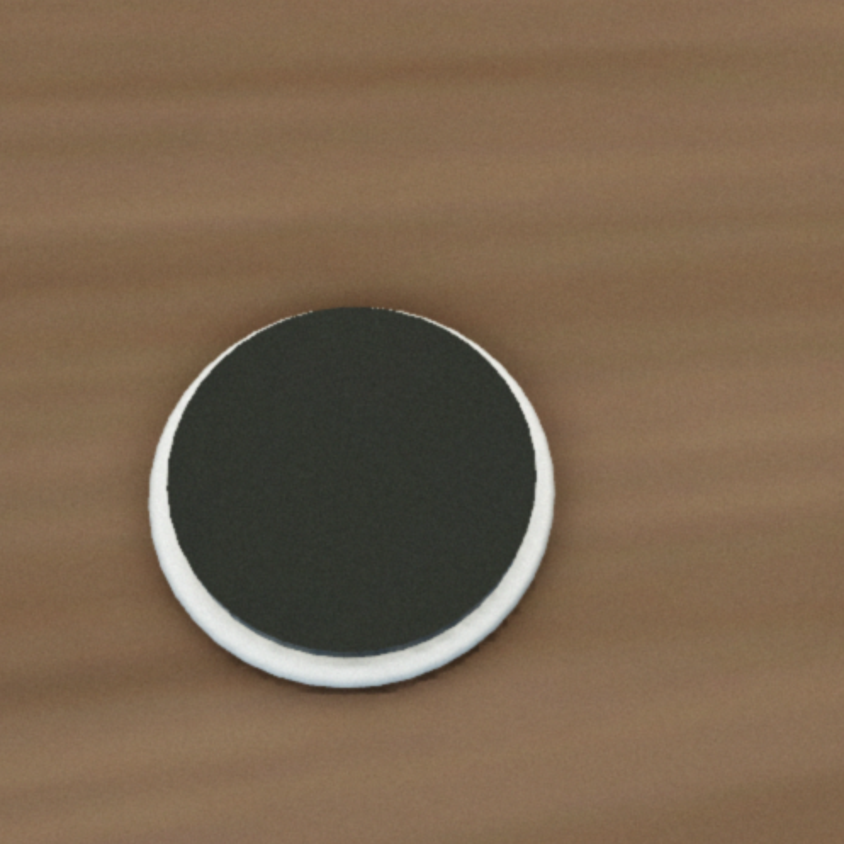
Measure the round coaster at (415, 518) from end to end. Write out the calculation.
Real size ≈ 4.8 cm
Edge pixels: (149, 497), (555, 497)
Size in pixels = 555 - 149 = 406 px
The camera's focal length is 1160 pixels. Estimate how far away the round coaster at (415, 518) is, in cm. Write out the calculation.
Depth = focal length · real size / size in pixels = 1160 · 4.8 / 406 = 13.7 cm
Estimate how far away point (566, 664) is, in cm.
14.0
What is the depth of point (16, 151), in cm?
15.5
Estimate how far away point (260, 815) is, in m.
0.13
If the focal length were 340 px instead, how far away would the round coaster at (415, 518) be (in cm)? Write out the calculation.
Depth = focal length · real size / size in pixels = 340 · 4.8 / 406 = 4.0 cm
